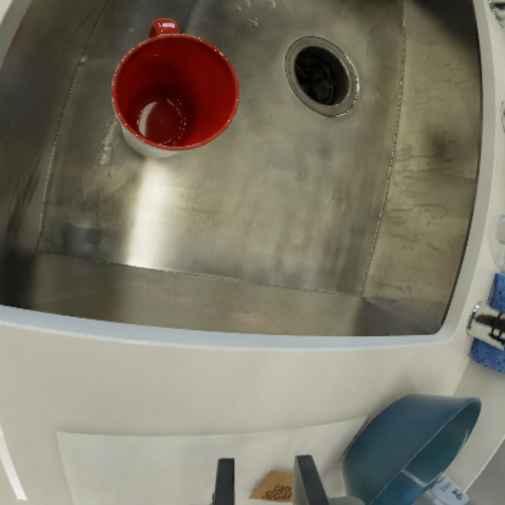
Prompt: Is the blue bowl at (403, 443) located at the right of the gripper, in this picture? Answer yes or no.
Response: yes

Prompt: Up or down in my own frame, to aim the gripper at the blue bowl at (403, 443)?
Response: Go down.

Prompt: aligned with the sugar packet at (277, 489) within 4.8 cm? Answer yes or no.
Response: no

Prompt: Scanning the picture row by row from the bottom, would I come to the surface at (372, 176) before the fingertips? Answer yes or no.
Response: No.

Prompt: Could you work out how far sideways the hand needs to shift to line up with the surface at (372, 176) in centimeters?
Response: 17.4 cm right, approximately.

